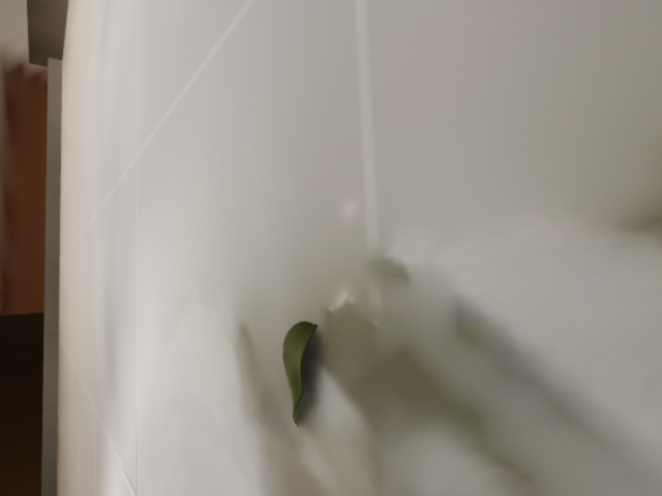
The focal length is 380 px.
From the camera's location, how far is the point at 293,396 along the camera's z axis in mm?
151

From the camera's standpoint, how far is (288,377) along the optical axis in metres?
0.163

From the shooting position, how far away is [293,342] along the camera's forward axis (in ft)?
0.516

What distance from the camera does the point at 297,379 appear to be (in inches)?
5.82

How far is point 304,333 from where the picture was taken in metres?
0.152

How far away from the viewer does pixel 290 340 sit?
161 millimetres

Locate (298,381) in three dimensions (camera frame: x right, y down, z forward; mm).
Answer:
(-13, 52, 147)

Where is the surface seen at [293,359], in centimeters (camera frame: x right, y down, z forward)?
(-1.5, 4.5, 15.3)

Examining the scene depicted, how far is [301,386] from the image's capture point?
5.68 inches

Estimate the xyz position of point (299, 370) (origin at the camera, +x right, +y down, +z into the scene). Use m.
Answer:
(-0.012, 0.046, 0.144)

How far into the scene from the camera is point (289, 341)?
0.532ft

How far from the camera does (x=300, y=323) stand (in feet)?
0.518
